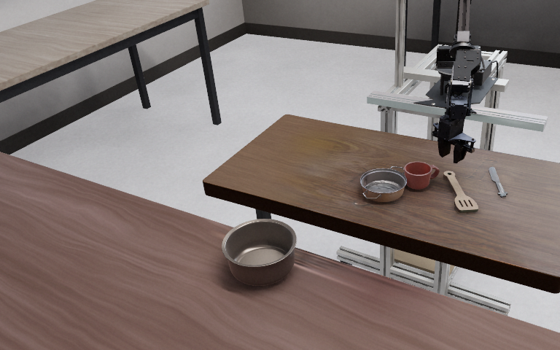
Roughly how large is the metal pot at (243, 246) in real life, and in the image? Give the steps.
Physical size ≈ 11.9 cm
Edges: (223, 252), (294, 252)
Apparent size = 294 − 223 = 71 px
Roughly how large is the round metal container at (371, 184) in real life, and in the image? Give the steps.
Physical size ≈ 10.1 cm
Edges: (362, 188), (406, 181)
Apparent size = √((406 − 362)² + (188 − 181)²) = 45 px
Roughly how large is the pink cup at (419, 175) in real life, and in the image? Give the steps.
Physical size ≈ 7.5 cm
Edges: (404, 175), (437, 175)
Apparent size = 437 − 404 = 33 px
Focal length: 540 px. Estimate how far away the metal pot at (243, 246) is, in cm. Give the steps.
Distance = focal length × physical size ÷ apparent size = 540 × 11.9 ÷ 71 = 90.5 cm
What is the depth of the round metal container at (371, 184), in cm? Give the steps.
Distance = focal length × physical size ÷ apparent size = 540 × 10.1 ÷ 45 = 121.2 cm
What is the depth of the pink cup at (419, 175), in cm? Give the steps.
Distance = focal length × physical size ÷ apparent size = 540 × 7.5 ÷ 33 = 122.7 cm
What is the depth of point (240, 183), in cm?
126.6
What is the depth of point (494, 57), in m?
1.688
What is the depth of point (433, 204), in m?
1.124
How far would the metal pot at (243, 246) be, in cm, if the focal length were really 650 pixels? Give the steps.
Distance = focal length × physical size ÷ apparent size = 650 × 11.9 ÷ 71 = 108.9 cm
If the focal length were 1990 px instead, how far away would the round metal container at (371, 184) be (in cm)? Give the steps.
Distance = focal length × physical size ÷ apparent size = 1990 × 10.1 ÷ 45 = 446.6 cm
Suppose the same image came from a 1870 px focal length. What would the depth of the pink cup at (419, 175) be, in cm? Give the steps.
Distance = focal length × physical size ÷ apparent size = 1870 × 7.5 ÷ 33 = 425.0 cm
